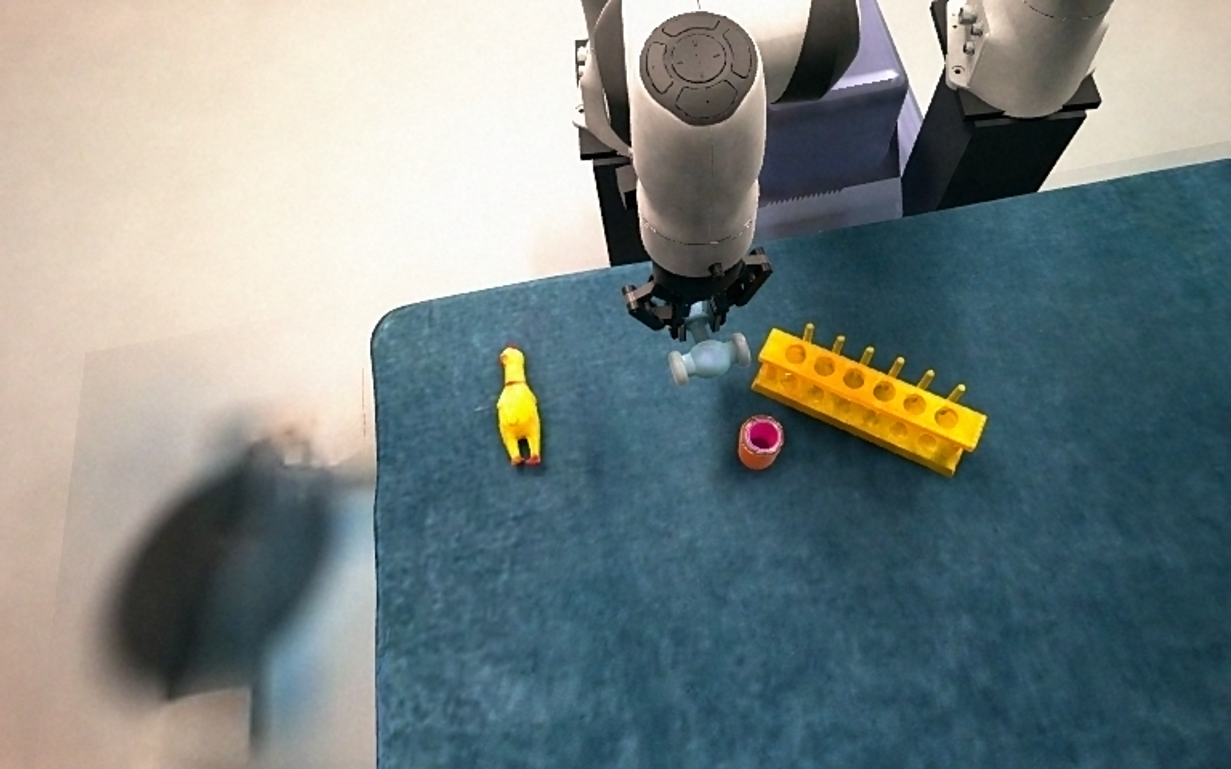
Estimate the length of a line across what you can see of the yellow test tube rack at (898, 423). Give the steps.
Physical size ≈ 22.6 cm
Opposite edges: (764, 345), (977, 440)
Size in the image = sqrt((977 - 764)^2 + (440 - 345)^2) = 233 px
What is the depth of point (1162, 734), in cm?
73.5
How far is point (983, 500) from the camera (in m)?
0.833
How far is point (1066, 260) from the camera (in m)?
0.934
